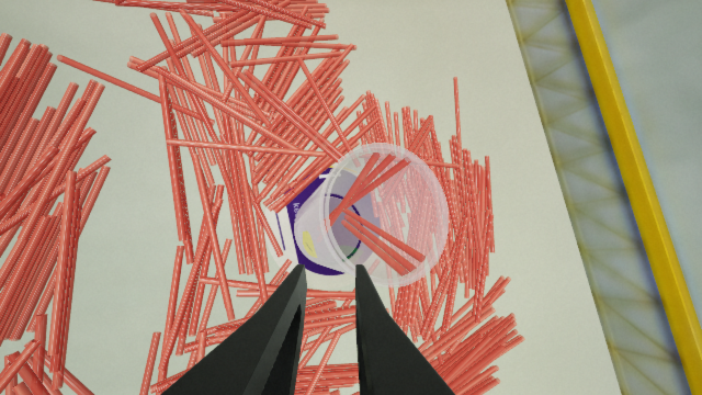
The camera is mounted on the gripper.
In the left-right direction, the red straw at (344,319) is displaced from the claw by 0.3 centimeters to the right.
The sideways correction needed to align the end effector with point (33,12) is 25.3 centimeters to the left.
The red straw at (344,319) sits 26.1 centimeters from the camera.
In camera coordinates, point (160,289) has a depth of 23.4 centimeters.
